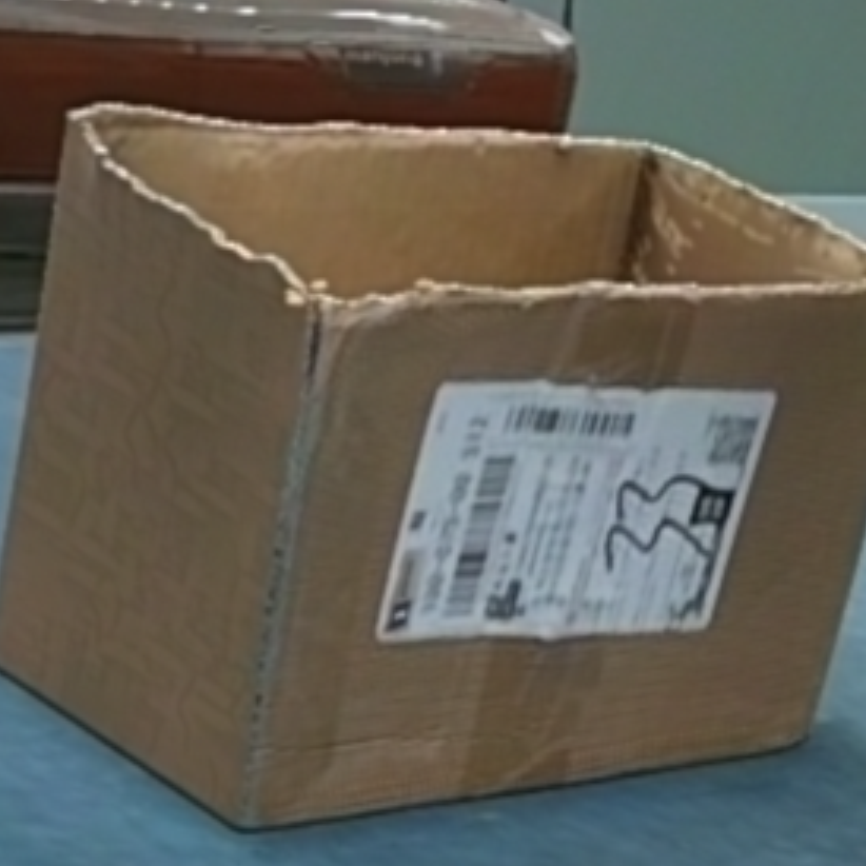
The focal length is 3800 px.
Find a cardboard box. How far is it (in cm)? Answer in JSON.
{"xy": [314, 339], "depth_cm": 97.9}
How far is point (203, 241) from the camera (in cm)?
99.3
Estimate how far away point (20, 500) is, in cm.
108.0
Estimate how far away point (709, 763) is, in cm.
116.4
